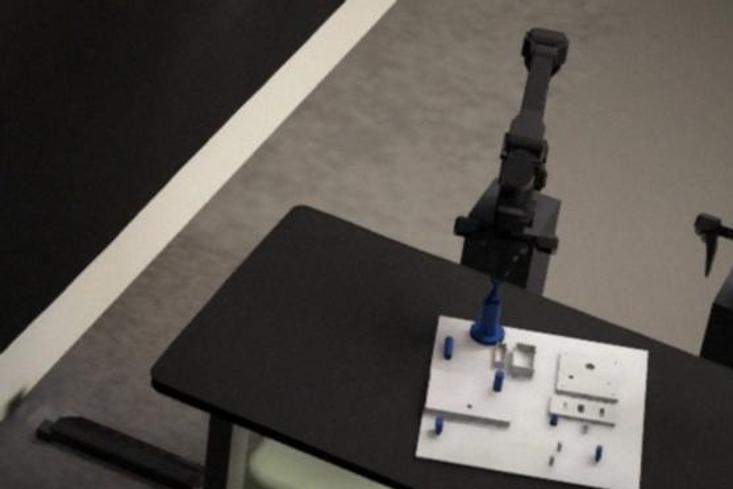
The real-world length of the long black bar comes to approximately 38cm.
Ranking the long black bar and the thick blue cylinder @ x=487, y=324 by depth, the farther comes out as the long black bar.
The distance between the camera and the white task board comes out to 437cm.
